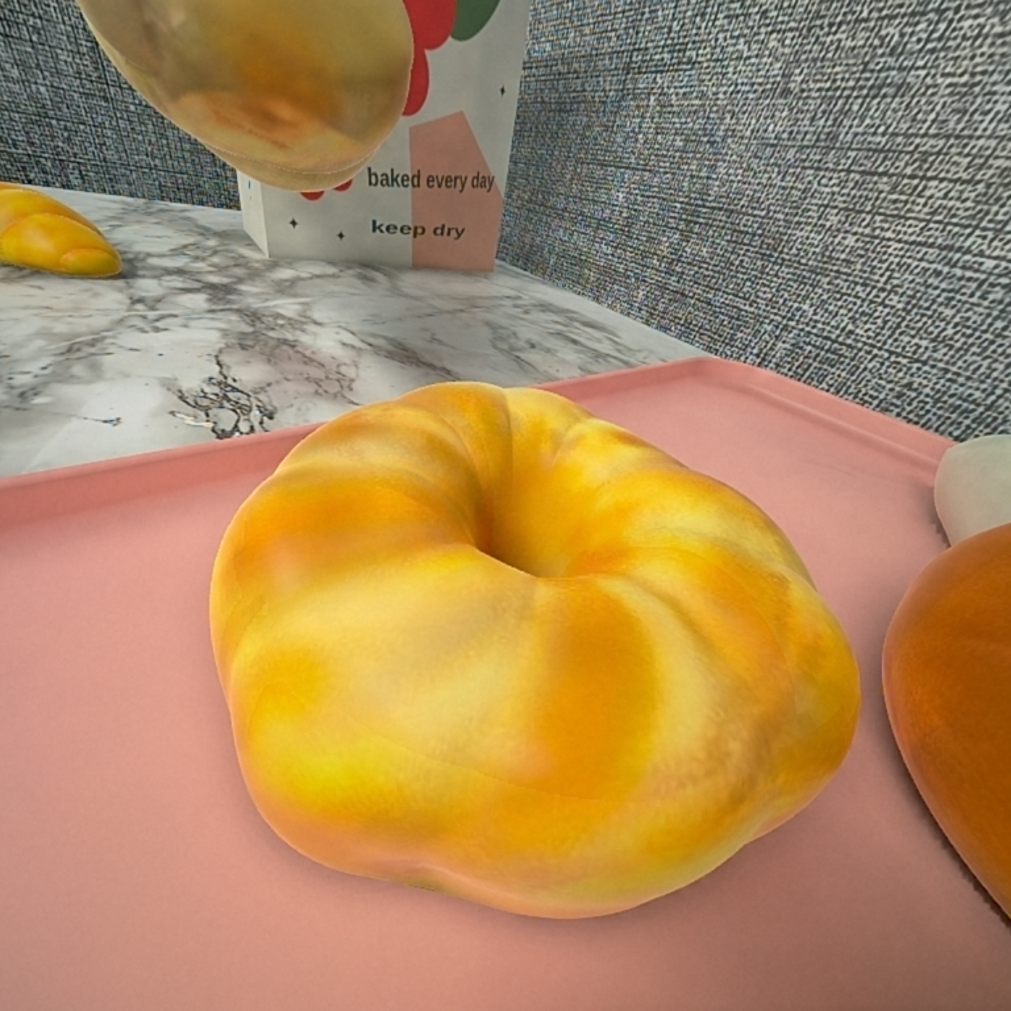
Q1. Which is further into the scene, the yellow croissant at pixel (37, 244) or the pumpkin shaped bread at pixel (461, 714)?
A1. The yellow croissant

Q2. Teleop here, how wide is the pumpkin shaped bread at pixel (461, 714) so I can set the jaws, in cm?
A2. 7.0 centimetres

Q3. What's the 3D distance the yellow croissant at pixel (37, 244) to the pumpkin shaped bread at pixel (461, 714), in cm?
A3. 31.5 centimetres

